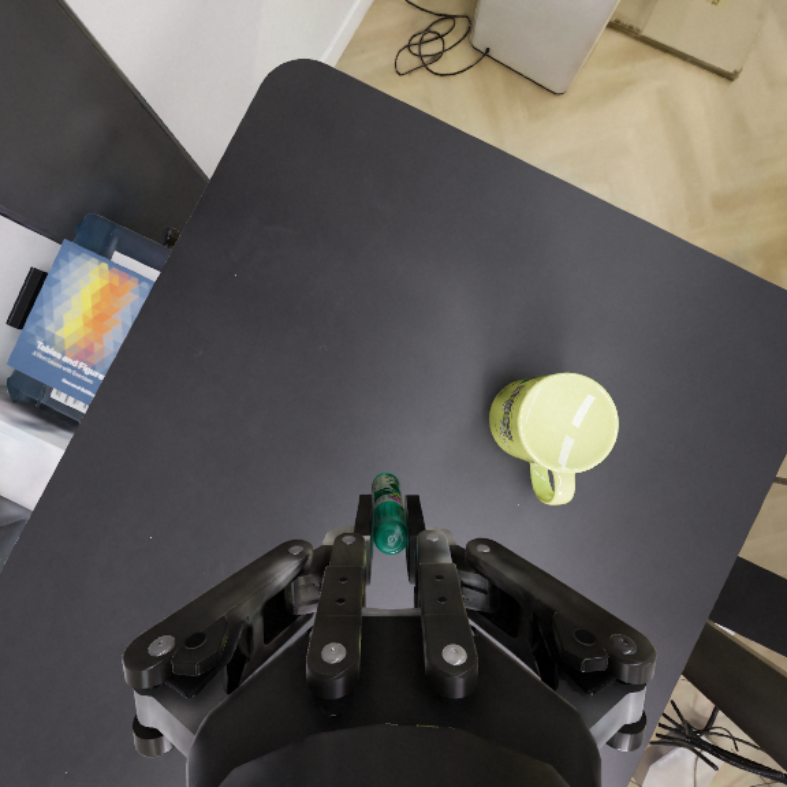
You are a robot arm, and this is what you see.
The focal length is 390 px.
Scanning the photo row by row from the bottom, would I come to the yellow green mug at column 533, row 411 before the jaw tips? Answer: No.
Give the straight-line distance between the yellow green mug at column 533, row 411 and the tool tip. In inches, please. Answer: Approx. 7.5 inches.
